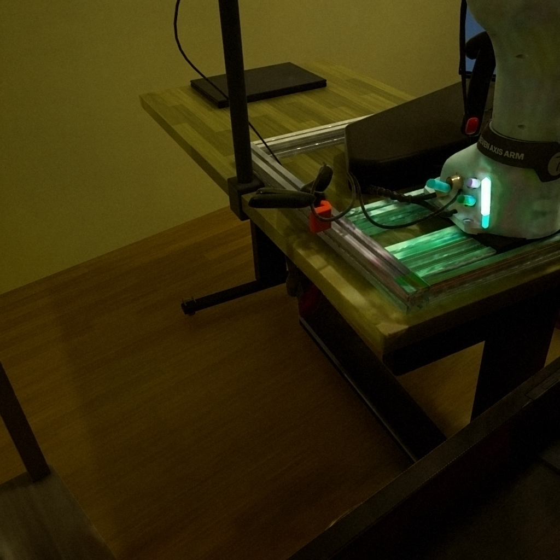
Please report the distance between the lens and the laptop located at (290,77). Approximately 5.5 ft.
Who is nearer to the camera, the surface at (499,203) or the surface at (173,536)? The surface at (499,203).
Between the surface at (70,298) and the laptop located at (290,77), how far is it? Approximately 3.7 ft.
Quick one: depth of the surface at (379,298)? Approximately 2.7 ft.
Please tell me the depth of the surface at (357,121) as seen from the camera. Approximately 4.0 ft.
